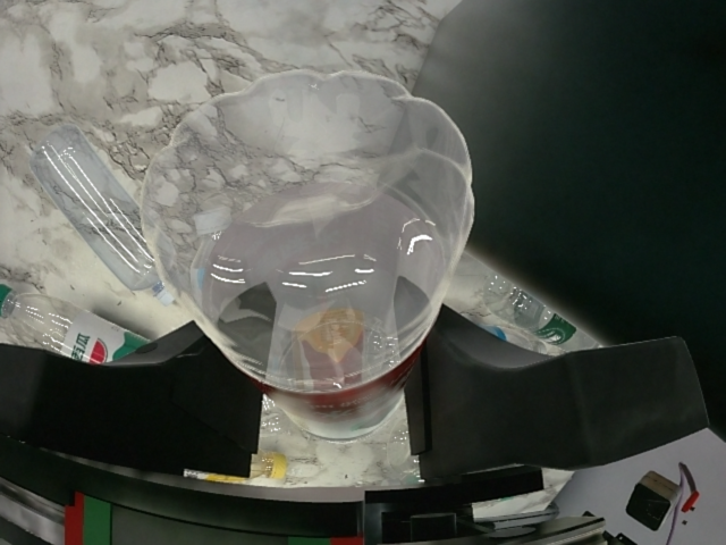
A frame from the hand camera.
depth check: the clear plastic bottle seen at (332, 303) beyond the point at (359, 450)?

no

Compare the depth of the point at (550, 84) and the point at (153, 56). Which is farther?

point at (153, 56)

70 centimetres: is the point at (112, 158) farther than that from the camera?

no

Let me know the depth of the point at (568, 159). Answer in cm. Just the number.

10.1

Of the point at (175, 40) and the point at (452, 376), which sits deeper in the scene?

point at (175, 40)

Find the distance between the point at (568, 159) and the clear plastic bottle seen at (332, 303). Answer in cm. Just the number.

9.7

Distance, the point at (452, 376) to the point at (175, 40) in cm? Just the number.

34.1

